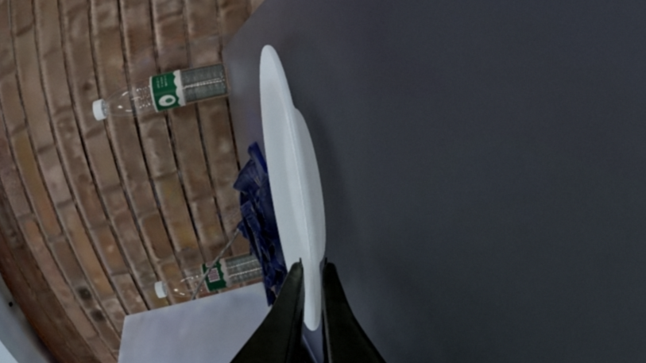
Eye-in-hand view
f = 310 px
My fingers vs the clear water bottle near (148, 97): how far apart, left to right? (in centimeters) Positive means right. -26.2
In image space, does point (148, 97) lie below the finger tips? no
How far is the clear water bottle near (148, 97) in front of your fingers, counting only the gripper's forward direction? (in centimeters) 35.3
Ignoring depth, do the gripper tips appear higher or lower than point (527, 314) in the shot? higher
